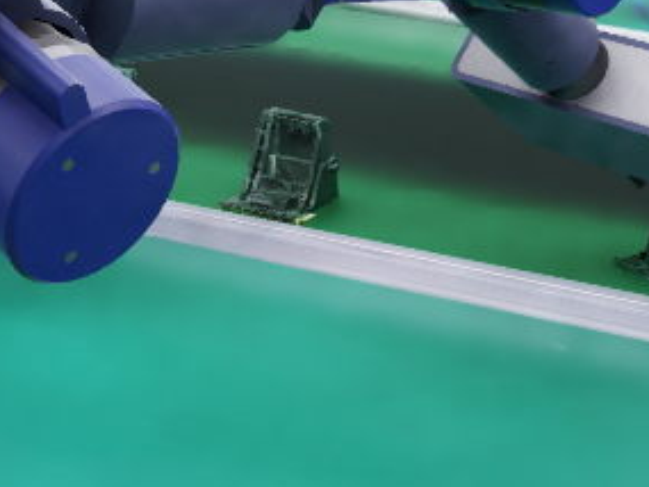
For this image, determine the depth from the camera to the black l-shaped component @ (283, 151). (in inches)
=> About 47in
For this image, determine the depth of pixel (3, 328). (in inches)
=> About 38in
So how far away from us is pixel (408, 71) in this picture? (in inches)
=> About 61in
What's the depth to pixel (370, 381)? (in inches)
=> About 37in
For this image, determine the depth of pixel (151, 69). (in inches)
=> About 59in
